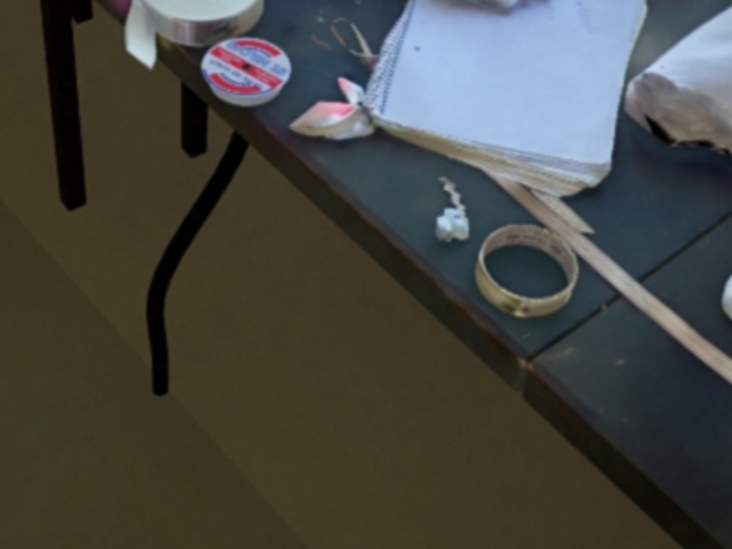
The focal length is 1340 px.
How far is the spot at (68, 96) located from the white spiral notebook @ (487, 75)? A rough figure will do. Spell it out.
ninety-nine centimetres
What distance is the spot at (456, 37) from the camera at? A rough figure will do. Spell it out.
one hundred twenty-eight centimetres
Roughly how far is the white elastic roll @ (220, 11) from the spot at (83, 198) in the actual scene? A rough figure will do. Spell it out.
one hundred six centimetres
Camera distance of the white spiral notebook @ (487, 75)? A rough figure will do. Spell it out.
one hundred twenty-five centimetres
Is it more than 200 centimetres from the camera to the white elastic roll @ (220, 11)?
no
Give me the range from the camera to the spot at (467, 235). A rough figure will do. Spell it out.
one hundred thirteen centimetres
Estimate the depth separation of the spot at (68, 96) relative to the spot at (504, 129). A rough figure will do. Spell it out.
eighty-four centimetres
